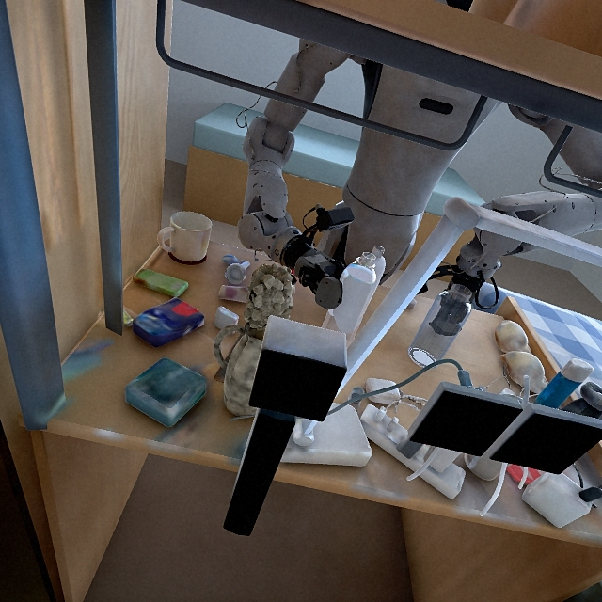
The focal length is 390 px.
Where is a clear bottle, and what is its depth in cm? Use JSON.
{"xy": [444, 310], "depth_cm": 71.3}
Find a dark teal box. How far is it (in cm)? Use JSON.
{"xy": [179, 390], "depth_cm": 54.7}
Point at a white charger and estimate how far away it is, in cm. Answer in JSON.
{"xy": [559, 493], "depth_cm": 54.6}
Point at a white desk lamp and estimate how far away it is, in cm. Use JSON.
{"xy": [385, 315], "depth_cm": 41.0}
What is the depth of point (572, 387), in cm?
70.8
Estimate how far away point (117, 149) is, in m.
0.472
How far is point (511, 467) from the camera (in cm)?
62.2
